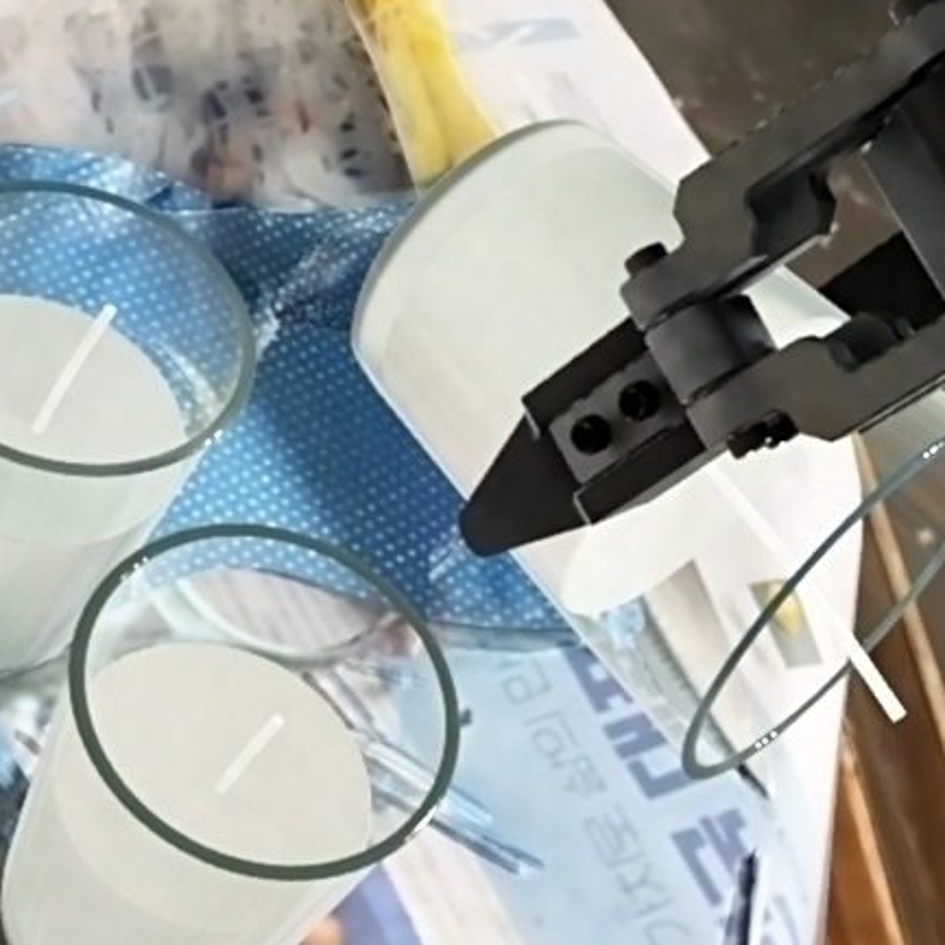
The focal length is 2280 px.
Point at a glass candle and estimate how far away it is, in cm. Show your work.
Position in the image: (238, 727)
Edges: (7, 942), (390, 584)
Span in pixels = sqrt((390 - 7)^2 + (942 - 584)^2) = 524 px
Actual span: about 9.8 cm
Distance = focal length * actual span / span in pixels = 2280 * 9.8 / 524 = 42.6 cm
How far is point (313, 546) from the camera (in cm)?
41.5
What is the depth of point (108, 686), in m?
0.417
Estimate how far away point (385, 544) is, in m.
0.532
